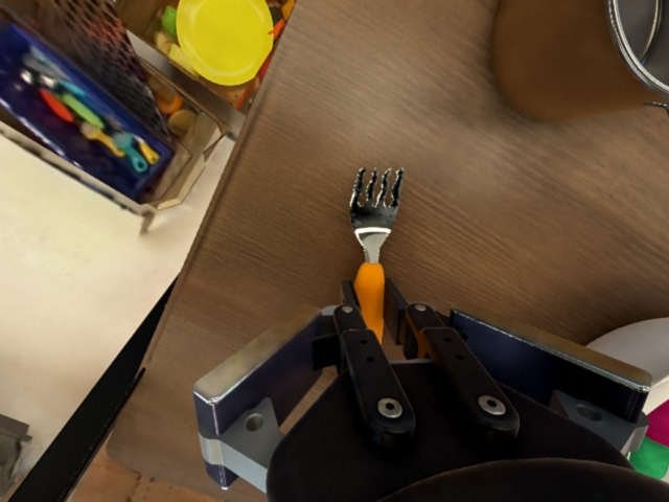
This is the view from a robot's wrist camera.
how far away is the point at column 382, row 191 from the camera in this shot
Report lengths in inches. 6 in.
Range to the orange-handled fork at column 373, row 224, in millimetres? 160 mm.
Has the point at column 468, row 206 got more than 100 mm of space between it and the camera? Yes.
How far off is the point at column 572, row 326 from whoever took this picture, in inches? 8 in.
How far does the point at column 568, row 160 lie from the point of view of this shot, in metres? 0.18 m.
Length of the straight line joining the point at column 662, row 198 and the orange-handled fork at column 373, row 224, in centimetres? 18 cm.
